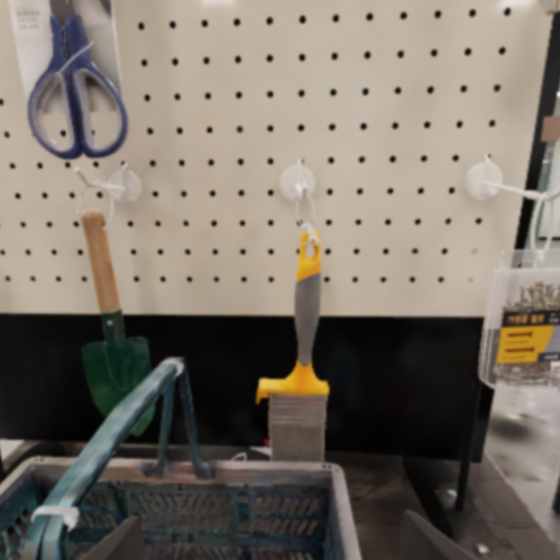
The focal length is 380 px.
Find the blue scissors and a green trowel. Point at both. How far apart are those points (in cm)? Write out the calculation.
Blue scissors: pixel (74, 56), depth ≈ 27.4 cm
Green trowel: pixel (128, 368), depth ≈ 36.2 cm
Gap across the image ≈ 23.6 cm
Depth gap = 36.2 - 27.4 = 8.8 cm
Straight-line distance = √(gap across the image² + depth gap²) = √(23.6² + 8.8²) = 25.2 cm
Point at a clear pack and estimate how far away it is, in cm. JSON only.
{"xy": [513, 325], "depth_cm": 30.6}
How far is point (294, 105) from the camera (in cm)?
35.6
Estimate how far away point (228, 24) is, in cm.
34.1
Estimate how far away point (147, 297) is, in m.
0.42
